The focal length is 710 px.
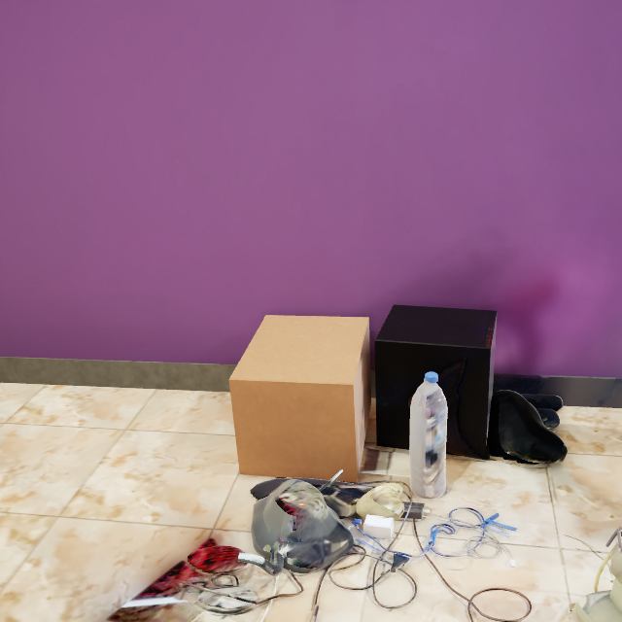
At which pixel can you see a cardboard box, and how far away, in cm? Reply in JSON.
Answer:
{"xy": [307, 432], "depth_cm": 182.9}

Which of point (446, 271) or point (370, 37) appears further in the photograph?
point (446, 271)

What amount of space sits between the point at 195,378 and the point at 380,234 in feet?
2.62

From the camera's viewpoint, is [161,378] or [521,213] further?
[161,378]

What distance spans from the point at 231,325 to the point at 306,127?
673 mm

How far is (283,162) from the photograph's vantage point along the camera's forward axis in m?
2.03

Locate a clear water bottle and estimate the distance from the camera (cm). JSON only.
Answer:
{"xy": [431, 437], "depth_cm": 171.2}

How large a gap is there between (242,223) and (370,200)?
394mm

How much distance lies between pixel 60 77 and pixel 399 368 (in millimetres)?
1287

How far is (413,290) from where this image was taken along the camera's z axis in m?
2.11

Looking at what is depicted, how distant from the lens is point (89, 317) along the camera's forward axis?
92.64 inches

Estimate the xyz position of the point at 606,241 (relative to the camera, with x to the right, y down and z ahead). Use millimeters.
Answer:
(820, -193, 1957)

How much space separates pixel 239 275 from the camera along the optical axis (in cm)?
219.6

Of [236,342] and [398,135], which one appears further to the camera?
[236,342]

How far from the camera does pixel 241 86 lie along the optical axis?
197.2 centimetres

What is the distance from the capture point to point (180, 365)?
92.78 inches

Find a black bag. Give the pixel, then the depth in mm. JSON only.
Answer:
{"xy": [513, 437], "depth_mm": 1898}

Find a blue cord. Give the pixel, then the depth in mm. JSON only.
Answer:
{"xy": [432, 529], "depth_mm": 1663}

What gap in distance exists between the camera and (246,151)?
2.04 m

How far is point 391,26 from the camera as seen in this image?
1.84m

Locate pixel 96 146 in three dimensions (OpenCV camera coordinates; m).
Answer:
(-0.642, -0.493, 2.116)
